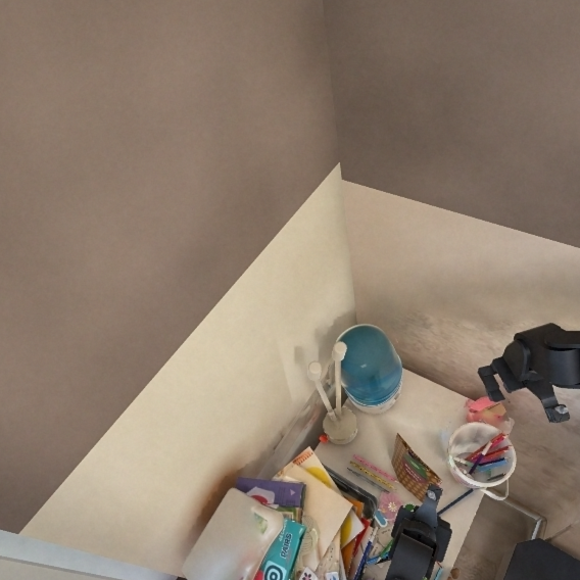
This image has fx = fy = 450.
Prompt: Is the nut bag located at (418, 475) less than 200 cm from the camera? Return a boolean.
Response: True

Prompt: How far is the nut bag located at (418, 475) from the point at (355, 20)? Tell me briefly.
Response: Estimated: 100.8 cm.

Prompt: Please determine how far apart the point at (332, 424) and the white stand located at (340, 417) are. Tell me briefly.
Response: About 3.3 cm apart.

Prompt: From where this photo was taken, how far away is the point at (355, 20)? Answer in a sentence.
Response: It's about 75.3 cm away.

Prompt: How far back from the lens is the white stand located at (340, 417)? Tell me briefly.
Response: 133.4 cm.

